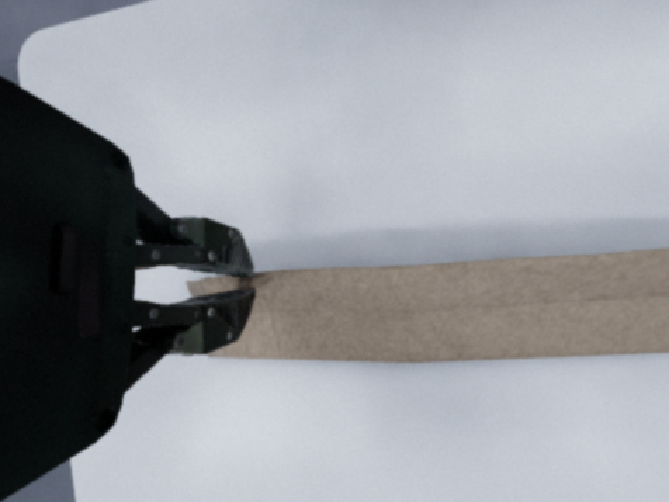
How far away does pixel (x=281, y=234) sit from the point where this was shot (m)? 0.241 m
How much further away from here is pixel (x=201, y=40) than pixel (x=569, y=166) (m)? 0.037 m
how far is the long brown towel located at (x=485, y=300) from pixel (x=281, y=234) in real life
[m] 0.184 m
